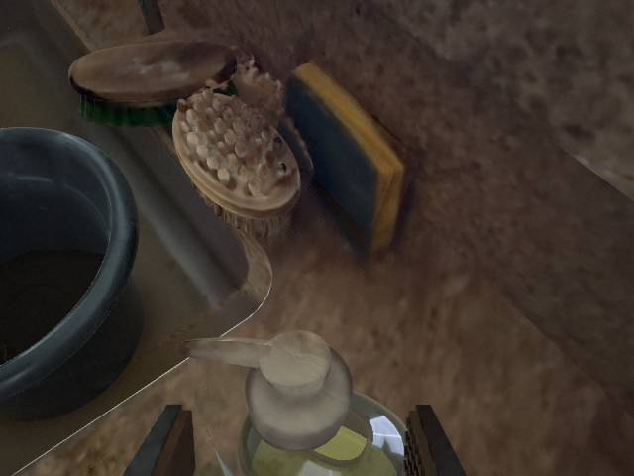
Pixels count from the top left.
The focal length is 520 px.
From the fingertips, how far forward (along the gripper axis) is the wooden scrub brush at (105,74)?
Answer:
Around 25.6 centimeters
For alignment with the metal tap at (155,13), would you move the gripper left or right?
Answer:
Left
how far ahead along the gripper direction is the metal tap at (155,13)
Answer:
Around 34.3 centimeters
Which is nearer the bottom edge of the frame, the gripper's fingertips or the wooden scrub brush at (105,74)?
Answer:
The gripper's fingertips
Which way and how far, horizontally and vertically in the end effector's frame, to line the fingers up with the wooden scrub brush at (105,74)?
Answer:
14.8 centimeters to the left, then 11.2 centimeters up
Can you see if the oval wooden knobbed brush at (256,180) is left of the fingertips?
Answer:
Yes
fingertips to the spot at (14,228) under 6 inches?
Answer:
No
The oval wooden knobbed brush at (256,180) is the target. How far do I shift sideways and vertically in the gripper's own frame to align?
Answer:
3.0 centimeters to the left, then 4.9 centimeters up
